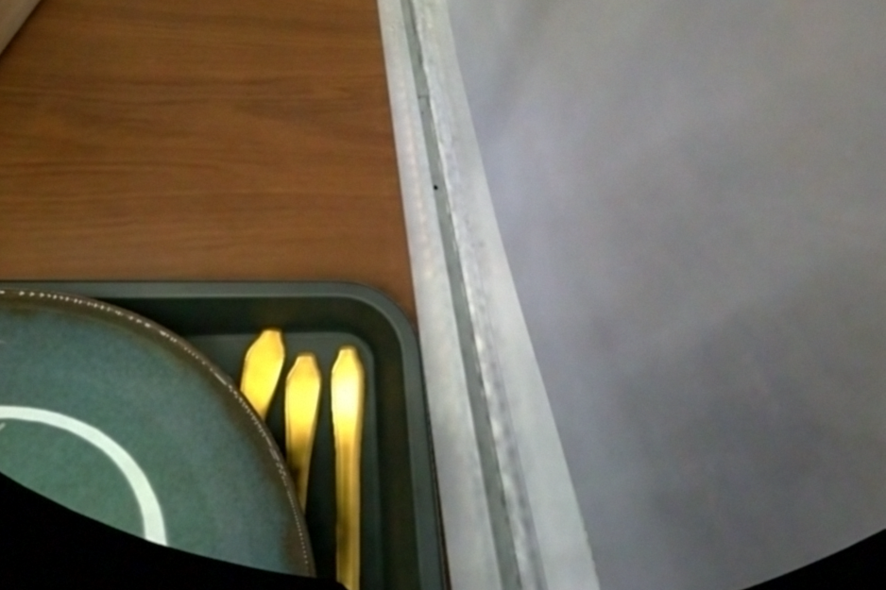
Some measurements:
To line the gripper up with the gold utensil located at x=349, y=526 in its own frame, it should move 1.8 centimetres to the left and 2.3 centimetres down.
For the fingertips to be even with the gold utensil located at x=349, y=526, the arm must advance 4.1 centimetres.
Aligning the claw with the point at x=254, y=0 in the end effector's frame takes 10.2 centimetres to the left and 22.5 centimetres up.
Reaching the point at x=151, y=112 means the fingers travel 13.4 centimetres to the left, 13.5 centimetres up and 14.2 centimetres forward.
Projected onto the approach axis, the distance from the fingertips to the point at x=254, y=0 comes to 21.7 centimetres.
